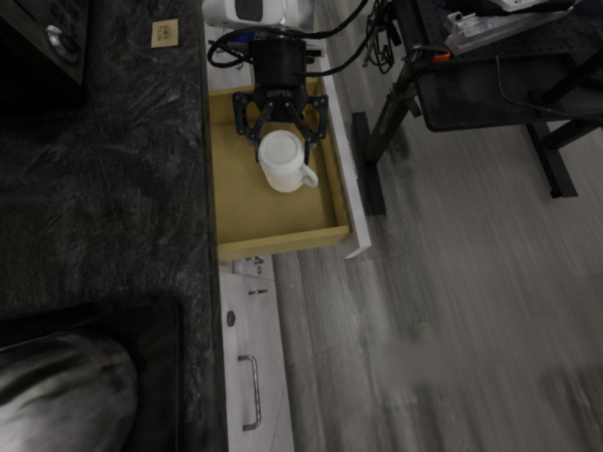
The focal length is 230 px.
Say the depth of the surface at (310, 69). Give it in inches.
58.7 inches
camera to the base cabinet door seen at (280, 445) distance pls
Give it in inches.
25.3 inches
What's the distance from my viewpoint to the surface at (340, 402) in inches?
39.9 inches
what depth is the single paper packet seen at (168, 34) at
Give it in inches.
16.1 inches
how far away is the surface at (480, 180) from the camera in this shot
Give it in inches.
50.2 inches
